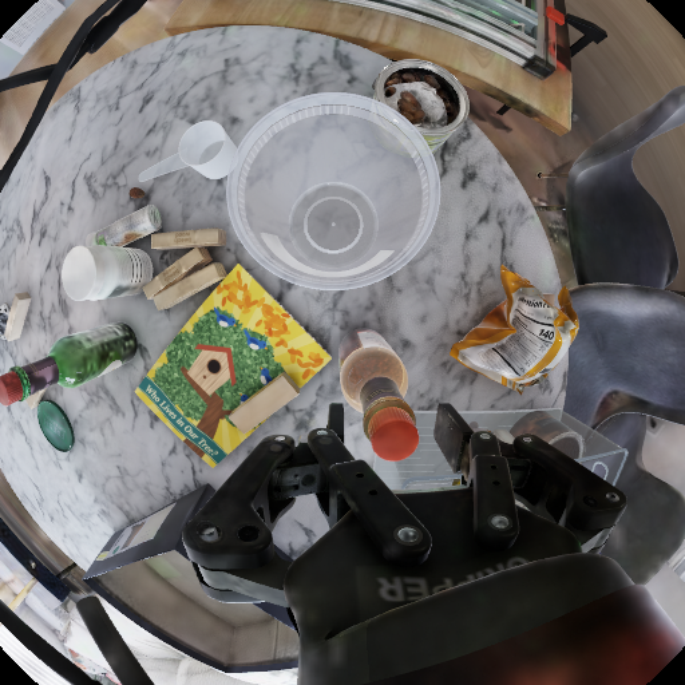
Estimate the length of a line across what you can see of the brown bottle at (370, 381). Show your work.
Physical span ≈ 4.7 cm
Edges: (342, 392), (406, 369)
Span in pixels = √((406 − 342)² + (392 − 369)²) = 68 px
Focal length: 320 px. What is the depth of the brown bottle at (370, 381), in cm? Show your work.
Depth = focal length × physical span ÷ span in pixels = 320 × 4.7 ÷ 68 = 22.1 cm
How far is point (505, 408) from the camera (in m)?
0.333
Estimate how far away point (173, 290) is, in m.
0.270
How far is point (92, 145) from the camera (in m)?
0.250
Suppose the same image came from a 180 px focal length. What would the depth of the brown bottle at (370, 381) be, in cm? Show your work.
Depth = focal length × physical span ÷ span in pixels = 180 × 4.7 ÷ 68 = 12.4 cm
